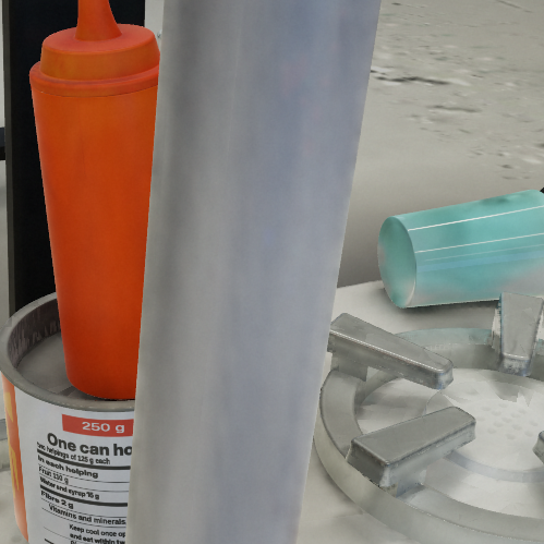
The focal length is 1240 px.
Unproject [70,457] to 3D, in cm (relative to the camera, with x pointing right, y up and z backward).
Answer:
(-5.1, -4.7, -31.0)

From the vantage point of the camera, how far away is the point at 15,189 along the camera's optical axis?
0.707 metres

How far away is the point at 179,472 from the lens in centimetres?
16.3

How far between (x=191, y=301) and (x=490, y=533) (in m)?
0.256

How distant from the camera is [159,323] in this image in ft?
0.513

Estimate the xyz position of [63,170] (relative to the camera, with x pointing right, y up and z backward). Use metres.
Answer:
(-0.050, 0.024, -0.294)

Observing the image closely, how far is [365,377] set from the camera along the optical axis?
454mm

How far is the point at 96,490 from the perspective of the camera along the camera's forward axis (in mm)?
314

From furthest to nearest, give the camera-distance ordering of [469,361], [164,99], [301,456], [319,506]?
[469,361]
[319,506]
[301,456]
[164,99]

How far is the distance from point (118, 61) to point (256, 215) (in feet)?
0.493

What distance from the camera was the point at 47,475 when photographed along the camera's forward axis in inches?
12.48

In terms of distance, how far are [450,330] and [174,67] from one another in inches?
14.32

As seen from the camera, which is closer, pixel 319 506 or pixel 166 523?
pixel 166 523

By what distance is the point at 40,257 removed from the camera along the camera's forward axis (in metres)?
0.733

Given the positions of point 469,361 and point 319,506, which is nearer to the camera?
point 319,506

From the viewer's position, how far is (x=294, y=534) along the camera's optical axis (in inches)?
6.93

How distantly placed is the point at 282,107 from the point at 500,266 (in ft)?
1.285
